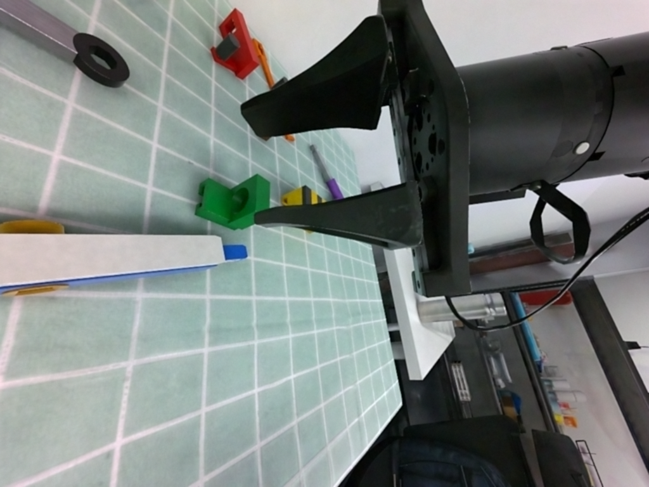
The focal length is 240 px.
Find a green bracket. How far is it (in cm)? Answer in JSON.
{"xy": [234, 214], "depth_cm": 20.9}
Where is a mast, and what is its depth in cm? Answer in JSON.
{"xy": [56, 267], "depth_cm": 10.1}
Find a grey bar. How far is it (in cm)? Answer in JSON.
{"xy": [11, 13], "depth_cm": 11.5}
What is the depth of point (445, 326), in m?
1.17
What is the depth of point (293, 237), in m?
0.31
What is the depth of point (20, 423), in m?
0.10
